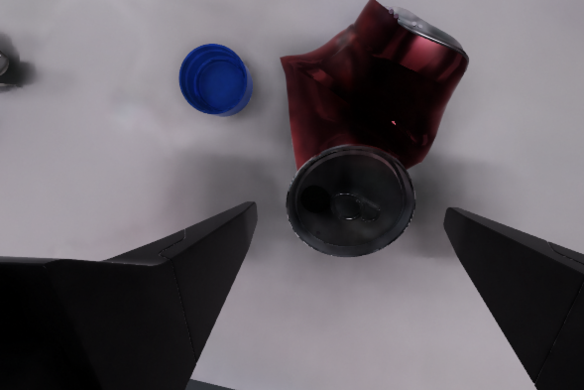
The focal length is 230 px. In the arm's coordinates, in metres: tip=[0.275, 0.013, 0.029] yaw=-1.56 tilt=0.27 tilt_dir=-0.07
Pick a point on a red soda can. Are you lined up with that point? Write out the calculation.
Red soda can: pixel (365, 87)
Going straight down, the gripper lands at: (344, 204)
Error right in the picture: about 0.008 m
Error up in the picture: about 0.060 m
Picture right, in the arm's axes = (cos(yaw), sin(yaw)) = (cos(-1.56), sin(-1.56)) = (0.011, -1.000)
Picture up, in the arm's axes = (-sin(yaw), cos(yaw)) = (1.000, 0.011)
Move = error right * picture right + error up * picture up = 0.008 * (0.011, -1.000) + 0.060 * (1.000, 0.011) = (0.060, -0.007) m
Target = tip + move = (0.275, 0.013) + (0.060, -0.007) = (0.335, 0.006) m
Distance to move = sqrt(0.060^2 + (-0.007)^2) = 0.060 m
Lined up (within 0.02 m)? 0.060 >= 0.02, so no
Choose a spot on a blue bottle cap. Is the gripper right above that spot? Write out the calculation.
Blue bottle cap: pixel (203, 83)
Going straight down, the gripper lands at: (344, 204)
Error right in the picture: about -0.087 m
Error up in the picture: about 0.071 m
Picture right, in the arm's axes = (cos(yaw), sin(yaw)) = (cos(-1.56), sin(-1.56)) = (0.011, -1.000)
Picture up, in the arm's axes = (-sin(yaw), cos(yaw)) = (1.000, 0.011)
Move = error right * picture right + error up * picture up = -0.087 * (0.011, -1.000) + 0.071 * (1.000, 0.011) = (0.070, 0.088) m
Target = tip + move = (0.275, 0.013) + (0.070, 0.088) = (0.345, 0.101) m
Distance to move = sqrt(0.070^2 + 0.088^2) = 0.112 m
Lined up (within 0.02 m)? 0.112 >= 0.02, so no
